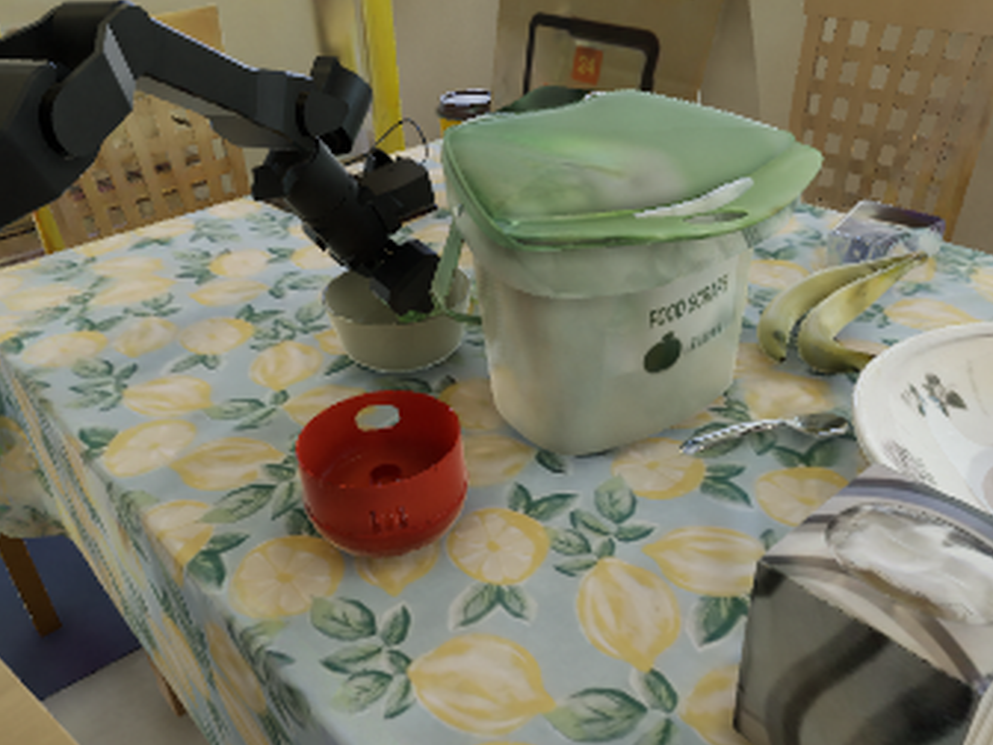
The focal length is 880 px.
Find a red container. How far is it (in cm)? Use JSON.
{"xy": [373, 468], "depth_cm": 69.2}
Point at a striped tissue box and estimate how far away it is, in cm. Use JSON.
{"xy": [905, 725], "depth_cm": 39.5}
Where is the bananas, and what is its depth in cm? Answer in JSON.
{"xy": [846, 288], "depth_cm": 85.4}
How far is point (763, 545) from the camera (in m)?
0.622
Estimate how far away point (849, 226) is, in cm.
98.6
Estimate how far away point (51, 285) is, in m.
1.049
